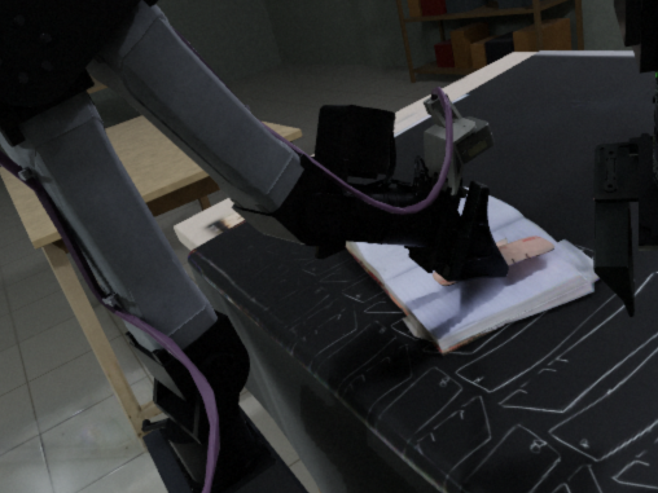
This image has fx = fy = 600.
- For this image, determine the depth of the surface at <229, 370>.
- 18.5 inches
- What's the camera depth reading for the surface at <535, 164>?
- 36.2 inches
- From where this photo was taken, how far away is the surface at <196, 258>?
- 40.1 inches
